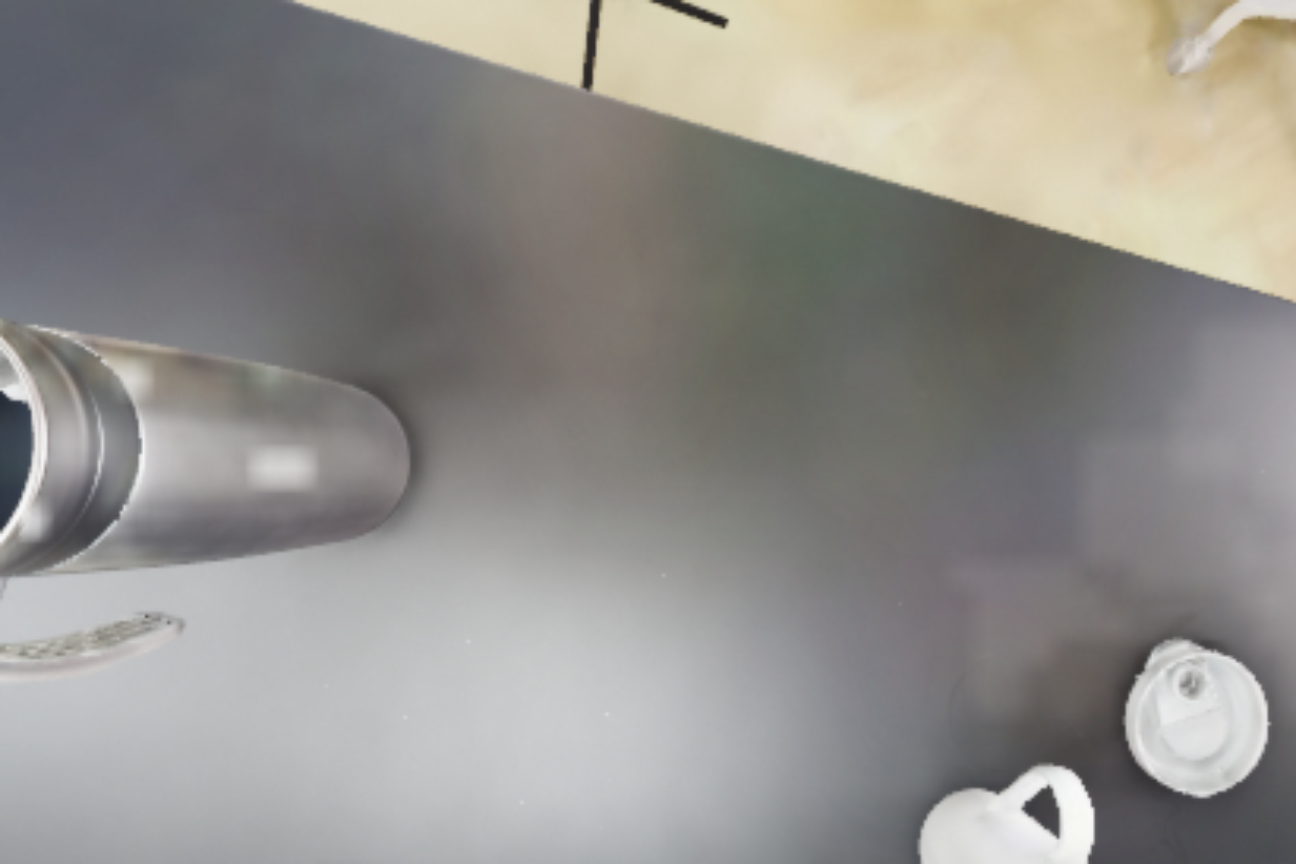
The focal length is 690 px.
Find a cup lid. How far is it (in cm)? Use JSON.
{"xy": [1187, 717], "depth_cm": 43.0}
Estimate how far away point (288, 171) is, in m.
0.415
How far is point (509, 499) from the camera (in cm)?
41.6
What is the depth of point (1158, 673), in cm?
41.8
